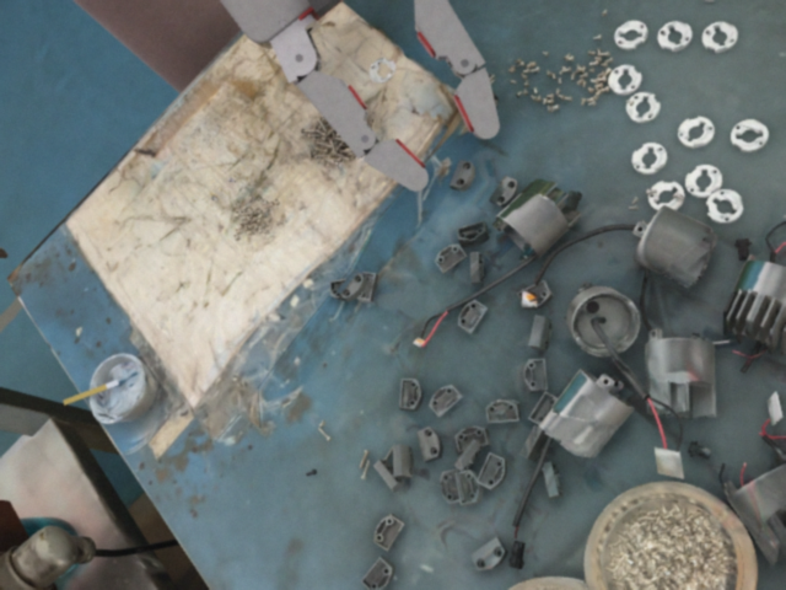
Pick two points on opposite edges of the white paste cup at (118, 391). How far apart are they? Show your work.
Real size ~ 6.2 cm
Edges: (94, 416), (146, 365)
Size in the image = sqrt((146 - 94)**2 + (416 - 365)**2) = 73 px
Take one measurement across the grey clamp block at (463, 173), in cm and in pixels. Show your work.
Real size ~ 2.5 cm
Edges: (458, 190), (468, 161)
Size in the image = sqrt((468 - 458)**2 + (190 - 161)**2) = 31 px
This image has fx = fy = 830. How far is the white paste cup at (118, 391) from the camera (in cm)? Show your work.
Distance from the camera = focal length * real size / size in the image = 830 * 6.2 / 73 = 70.5 cm
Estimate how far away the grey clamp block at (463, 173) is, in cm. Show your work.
Distance from the camera = focal length * real size / size in the image = 830 * 2.5 / 31 = 66.9 cm
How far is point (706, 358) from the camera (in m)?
0.529
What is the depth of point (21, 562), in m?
0.818
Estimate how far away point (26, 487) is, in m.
1.185
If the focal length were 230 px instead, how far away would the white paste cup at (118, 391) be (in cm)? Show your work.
Distance from the camera = focal length * real size / size in the image = 230 * 6.2 / 73 = 19.5 cm
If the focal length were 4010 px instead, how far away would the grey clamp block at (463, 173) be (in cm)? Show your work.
Distance from the camera = focal length * real size / size in the image = 4010 * 2.5 / 31 = 323.4 cm
